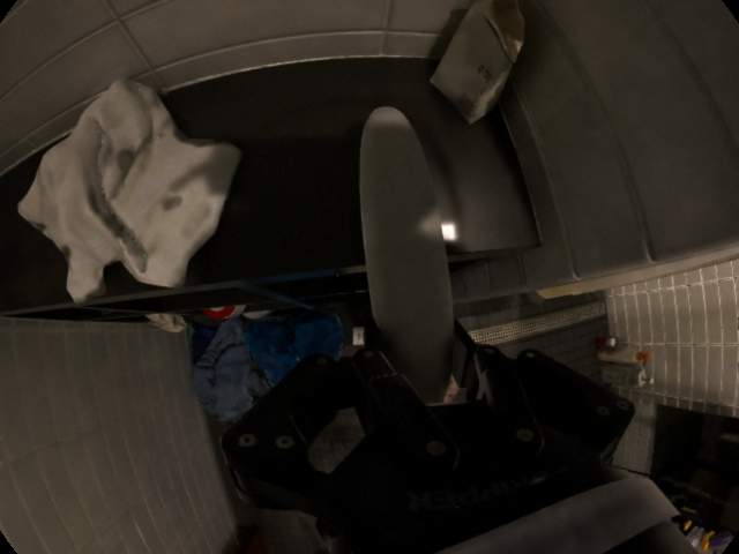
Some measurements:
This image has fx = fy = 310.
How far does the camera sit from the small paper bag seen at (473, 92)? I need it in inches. 8.7 inches
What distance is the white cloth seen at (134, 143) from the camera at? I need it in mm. 198 millimetres
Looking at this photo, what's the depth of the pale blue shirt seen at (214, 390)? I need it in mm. 924 millimetres
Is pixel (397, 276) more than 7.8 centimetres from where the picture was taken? Yes
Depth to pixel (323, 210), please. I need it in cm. 22.8 centimetres
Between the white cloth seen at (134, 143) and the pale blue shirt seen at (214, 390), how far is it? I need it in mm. 946 millimetres
